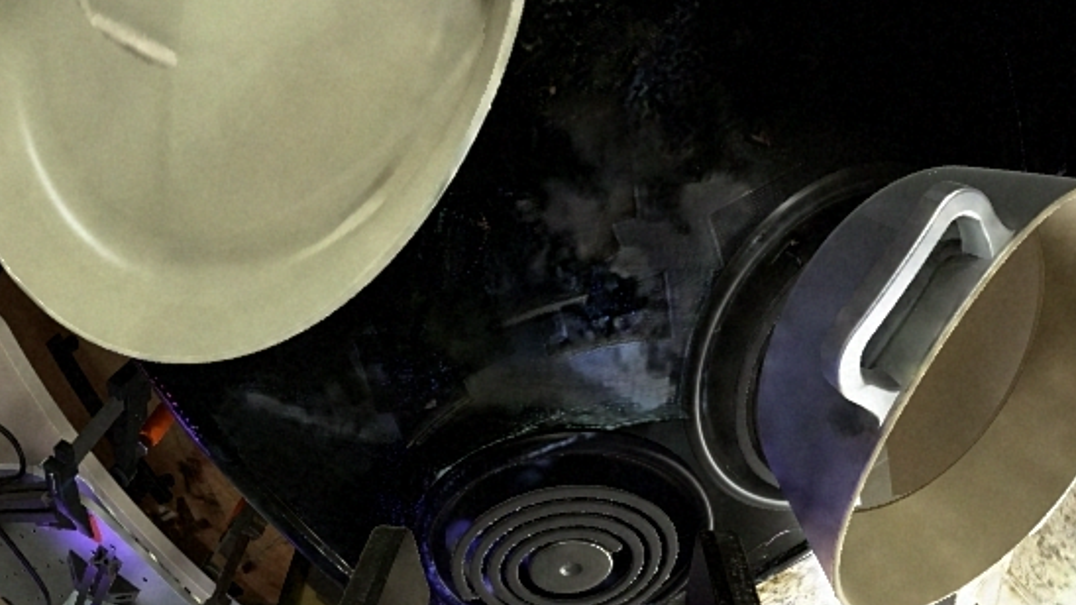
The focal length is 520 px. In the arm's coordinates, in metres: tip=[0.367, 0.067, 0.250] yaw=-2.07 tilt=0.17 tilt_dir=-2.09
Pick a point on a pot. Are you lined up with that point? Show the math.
Pot: pixel (872, 380)
Where the gripper would land: (516, 266)
Error right in the image ≈ 0.104 m
Error up in the image ≈ -0.006 m
Image right, in the arm's axes = (cos(yaw), sin(yaw)) = (cos(-2.07), sin(-2.07)) = (-0.479, -0.878)
Image up, in the arm's axes = (-sin(yaw), cos(yaw)) = (0.878, -0.479)
Move = error right × image right + error up × image up = 0.104 × (-0.479, -0.878) + (-0.006) × (0.878, -0.479) = (-0.055, -0.088) m
Target = tip + move = (0.367, 0.067) + (-0.055, -0.088) = (0.312, -0.021) m
Distance to move = √((-0.055)² + (-0.088)²) = 0.104 m
Lined up (within 0.02 m)? 0.104 ≥ 0.02, so no
